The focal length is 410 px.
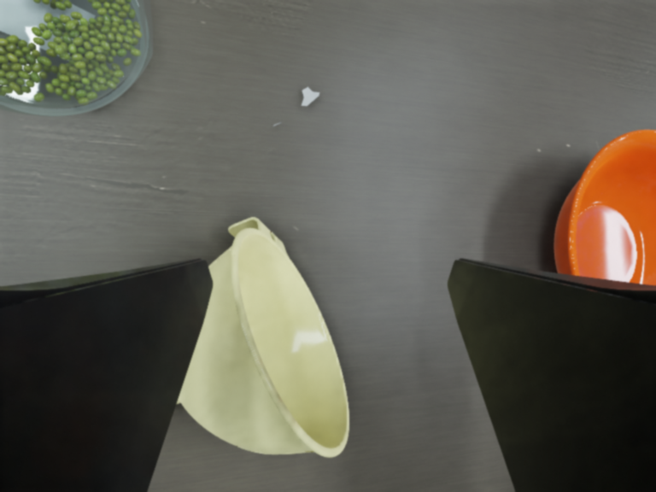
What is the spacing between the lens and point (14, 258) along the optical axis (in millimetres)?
221

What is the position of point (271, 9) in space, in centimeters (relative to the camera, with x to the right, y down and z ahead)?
(-3.8, -15.9, 27.4)

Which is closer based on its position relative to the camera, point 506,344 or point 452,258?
point 506,344

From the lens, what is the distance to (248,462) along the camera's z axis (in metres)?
0.252

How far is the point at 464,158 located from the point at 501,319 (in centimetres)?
24.9

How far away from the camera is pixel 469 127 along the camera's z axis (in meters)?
0.318

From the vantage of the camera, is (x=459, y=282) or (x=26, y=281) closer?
(x=459, y=282)

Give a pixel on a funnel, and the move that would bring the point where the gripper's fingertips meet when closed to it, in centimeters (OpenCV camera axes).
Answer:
(266, 329), offset (-4.0, 4.6, 13.5)

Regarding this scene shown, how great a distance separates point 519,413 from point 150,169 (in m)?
0.232

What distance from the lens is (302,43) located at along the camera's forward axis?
279mm

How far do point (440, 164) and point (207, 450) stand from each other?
251 mm

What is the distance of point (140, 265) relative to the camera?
240 millimetres

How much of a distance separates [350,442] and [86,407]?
0.788 feet

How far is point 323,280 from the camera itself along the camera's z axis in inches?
10.79

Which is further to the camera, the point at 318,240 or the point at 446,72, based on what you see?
the point at 446,72

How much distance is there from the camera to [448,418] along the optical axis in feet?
0.975

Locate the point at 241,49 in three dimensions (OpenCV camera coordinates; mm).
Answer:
(-57, -129, 266)

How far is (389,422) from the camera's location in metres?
0.283
